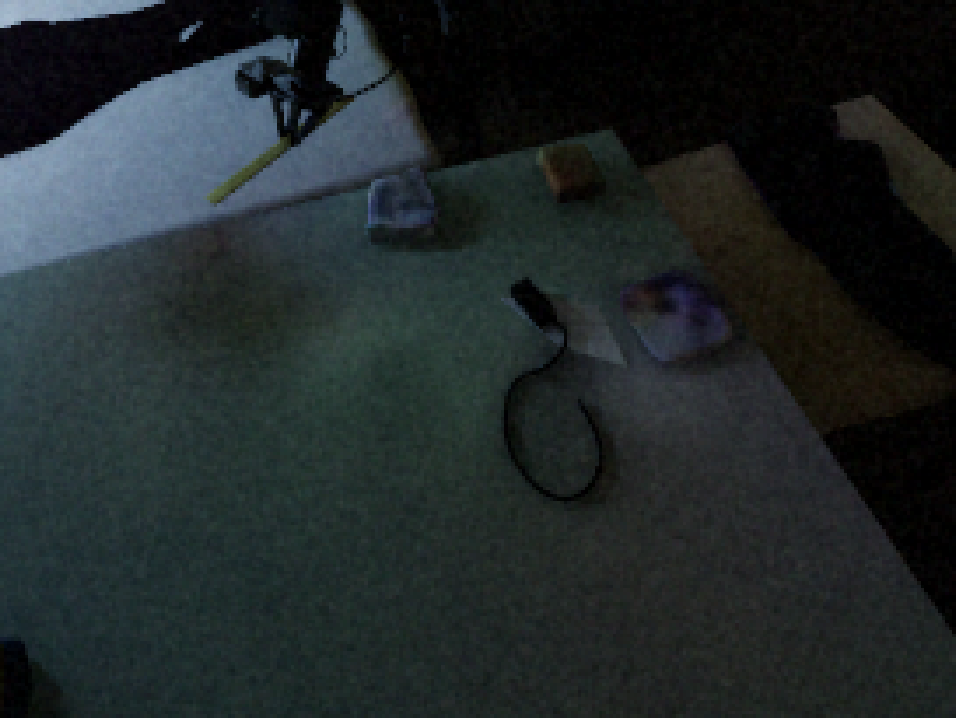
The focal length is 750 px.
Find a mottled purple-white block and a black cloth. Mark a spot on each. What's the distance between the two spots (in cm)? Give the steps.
Mottled purple-white block: at (695, 327), depth ≈ 93.4 cm
Black cloth: at (929, 306), depth ≈ 108.7 cm
Gap in the image plane ≈ 39.5 cm
Depth gap = 108.7 − 93.4 = 15.3 cm
Straight-line distance = √(gap in the image plane² + depth gap²) = √(39.5² + 15.3²) = 42.4 cm
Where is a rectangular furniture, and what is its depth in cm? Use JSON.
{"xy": [852, 383], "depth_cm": 106.5}
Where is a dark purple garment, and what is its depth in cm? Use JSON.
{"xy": [1, 71], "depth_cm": 146.9}
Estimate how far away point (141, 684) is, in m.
0.77
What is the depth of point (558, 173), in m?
1.09
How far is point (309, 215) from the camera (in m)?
1.14
